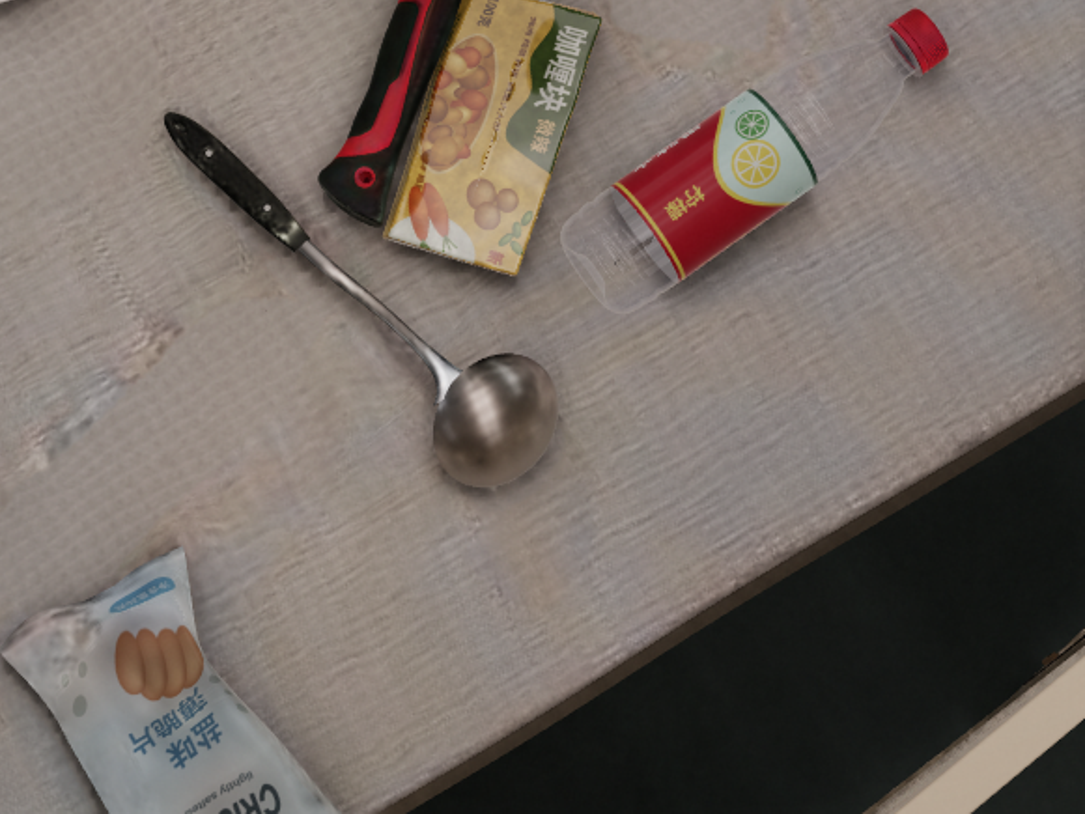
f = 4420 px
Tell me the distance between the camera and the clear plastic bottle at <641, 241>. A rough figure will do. Maybe 8 ft.
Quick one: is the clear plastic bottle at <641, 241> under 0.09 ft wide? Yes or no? no
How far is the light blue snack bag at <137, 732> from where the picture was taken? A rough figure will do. Depth: 8 ft.
